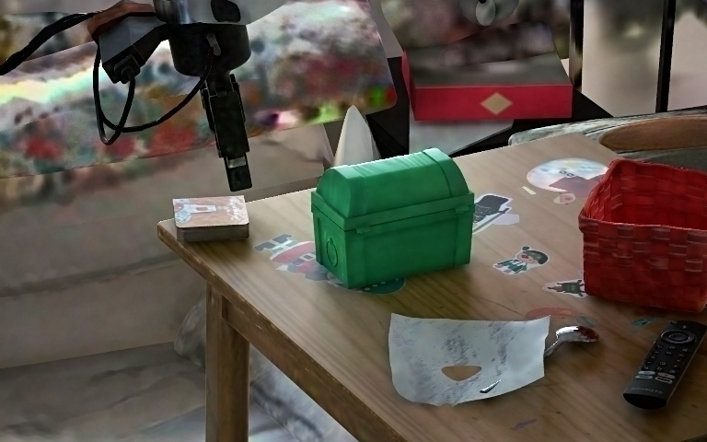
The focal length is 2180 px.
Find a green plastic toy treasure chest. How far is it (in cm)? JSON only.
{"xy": [410, 222], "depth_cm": 203.1}
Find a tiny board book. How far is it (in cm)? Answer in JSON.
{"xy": [214, 217], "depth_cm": 213.9}
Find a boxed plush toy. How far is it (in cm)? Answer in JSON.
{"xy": [526, 35], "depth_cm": 359.6}
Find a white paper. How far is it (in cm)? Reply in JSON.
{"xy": [411, 379], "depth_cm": 185.9}
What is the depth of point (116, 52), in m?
1.978
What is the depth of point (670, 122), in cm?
323.5
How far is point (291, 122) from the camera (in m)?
3.236
